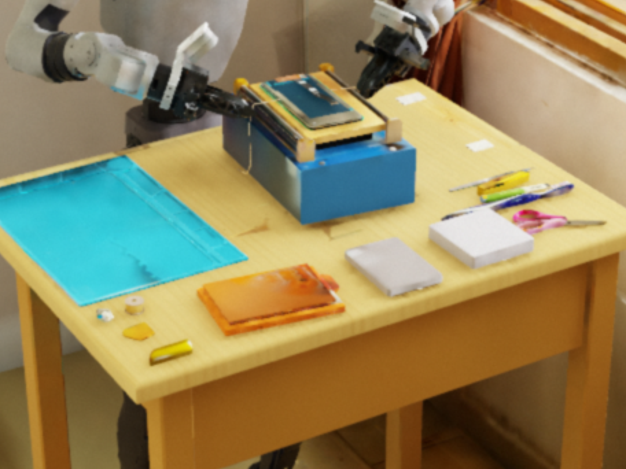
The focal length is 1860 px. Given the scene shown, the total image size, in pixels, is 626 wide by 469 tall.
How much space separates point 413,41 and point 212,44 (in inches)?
11.78

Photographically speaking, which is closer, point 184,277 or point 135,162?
point 184,277

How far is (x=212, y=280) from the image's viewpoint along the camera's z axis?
7.388ft

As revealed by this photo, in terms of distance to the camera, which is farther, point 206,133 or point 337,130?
point 206,133

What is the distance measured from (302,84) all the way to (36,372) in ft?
1.724

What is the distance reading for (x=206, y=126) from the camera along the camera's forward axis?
2718 millimetres

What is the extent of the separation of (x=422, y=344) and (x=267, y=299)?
0.235 meters

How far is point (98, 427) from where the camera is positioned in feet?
10.839

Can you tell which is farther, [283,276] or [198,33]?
[198,33]

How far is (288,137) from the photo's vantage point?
7.894 feet

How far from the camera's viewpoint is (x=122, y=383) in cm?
208.0

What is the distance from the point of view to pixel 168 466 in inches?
84.73

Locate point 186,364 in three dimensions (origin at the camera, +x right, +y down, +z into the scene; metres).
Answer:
(-0.142, 0.146, 2.085)

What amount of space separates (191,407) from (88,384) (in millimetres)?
1324

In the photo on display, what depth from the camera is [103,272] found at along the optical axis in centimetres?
226.6

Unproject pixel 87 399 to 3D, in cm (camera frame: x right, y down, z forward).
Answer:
(-41.2, 30.2, 338.2)

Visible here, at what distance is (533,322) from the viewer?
238.9 centimetres
